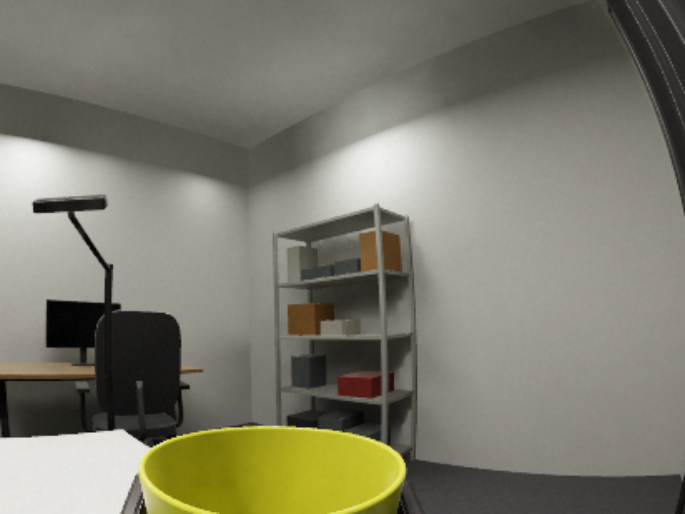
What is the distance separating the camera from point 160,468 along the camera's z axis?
0.317ft

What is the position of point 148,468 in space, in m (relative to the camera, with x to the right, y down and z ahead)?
(-0.053, 0.061, 0.088)

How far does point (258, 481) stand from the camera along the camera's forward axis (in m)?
0.13

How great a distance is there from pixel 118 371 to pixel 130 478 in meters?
1.29

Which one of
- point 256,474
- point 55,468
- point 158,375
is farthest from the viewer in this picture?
point 158,375

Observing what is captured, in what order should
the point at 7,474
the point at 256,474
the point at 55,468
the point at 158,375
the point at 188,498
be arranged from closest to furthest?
the point at 188,498 → the point at 256,474 → the point at 7,474 → the point at 55,468 → the point at 158,375

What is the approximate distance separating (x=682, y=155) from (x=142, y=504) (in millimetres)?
1528

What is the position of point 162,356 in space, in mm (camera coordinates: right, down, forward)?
(-913, 516, 1754)

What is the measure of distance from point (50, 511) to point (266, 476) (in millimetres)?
532

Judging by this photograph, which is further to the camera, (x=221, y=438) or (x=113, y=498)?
(x=113, y=498)

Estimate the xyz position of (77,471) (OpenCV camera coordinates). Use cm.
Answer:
(-48.5, 41.3, 51.4)

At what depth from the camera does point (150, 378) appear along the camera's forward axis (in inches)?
67.17

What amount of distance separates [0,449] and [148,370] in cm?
123.9

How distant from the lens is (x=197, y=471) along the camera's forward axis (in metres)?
0.11

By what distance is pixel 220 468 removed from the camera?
0.12m

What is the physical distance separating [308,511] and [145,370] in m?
1.91

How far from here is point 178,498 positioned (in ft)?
0.33

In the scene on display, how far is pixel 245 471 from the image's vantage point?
0.414ft

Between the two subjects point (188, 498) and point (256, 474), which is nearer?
point (188, 498)

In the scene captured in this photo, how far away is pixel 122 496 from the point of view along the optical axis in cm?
46.1

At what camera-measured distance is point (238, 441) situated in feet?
0.42

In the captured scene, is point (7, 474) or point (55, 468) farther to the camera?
point (55, 468)

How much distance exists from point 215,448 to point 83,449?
813 millimetres
